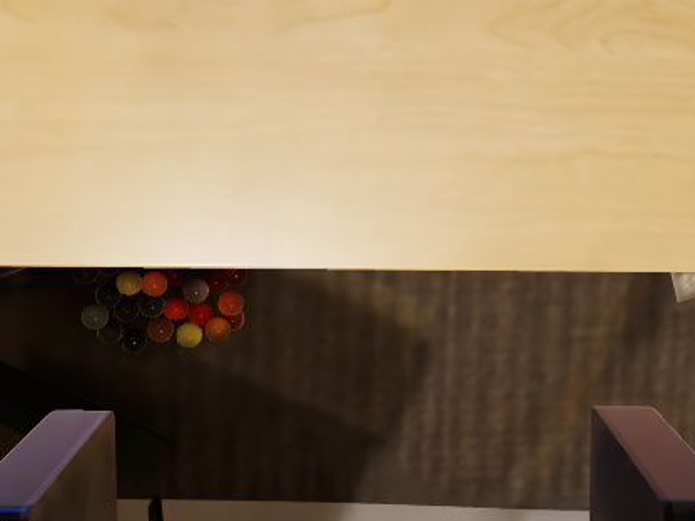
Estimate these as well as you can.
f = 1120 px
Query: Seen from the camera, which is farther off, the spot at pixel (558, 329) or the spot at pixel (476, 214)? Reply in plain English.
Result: The spot at pixel (558, 329).
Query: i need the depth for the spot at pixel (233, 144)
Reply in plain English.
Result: Around 502 mm.
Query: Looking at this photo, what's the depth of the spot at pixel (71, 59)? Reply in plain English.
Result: About 482 mm from the camera.
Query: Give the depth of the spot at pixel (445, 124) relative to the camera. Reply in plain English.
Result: 520 mm from the camera.
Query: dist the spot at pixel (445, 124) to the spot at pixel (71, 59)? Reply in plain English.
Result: Just about 170 mm.
